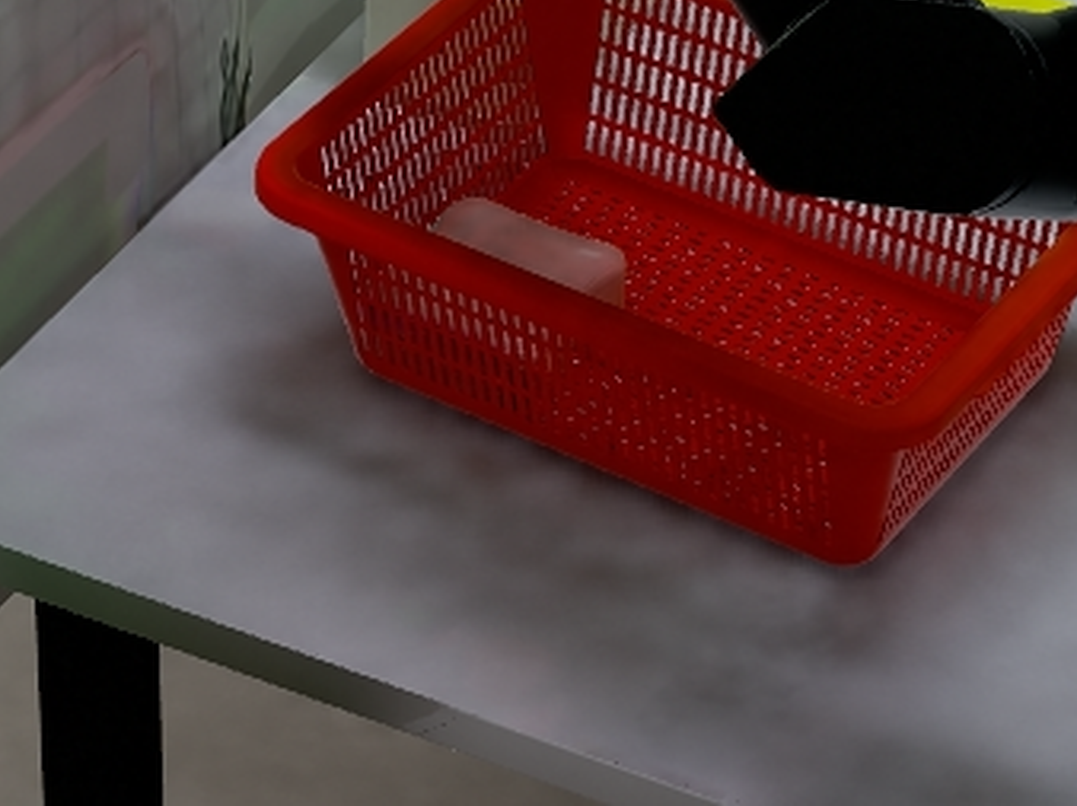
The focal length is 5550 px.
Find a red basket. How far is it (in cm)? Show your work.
Pixel: (731, 399)
Edge pixels: (347, 76), (1009, 407)
Apparent size = √((1009 - 347)² + (407 - 76)²) = 740 px
Physical size ≈ 31.9 cm
Depth = focal length × physical size / apparent size = 5550 × 31.9 / 740 = 239.2 cm
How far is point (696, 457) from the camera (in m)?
2.348
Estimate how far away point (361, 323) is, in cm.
237.6
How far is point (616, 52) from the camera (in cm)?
249.7
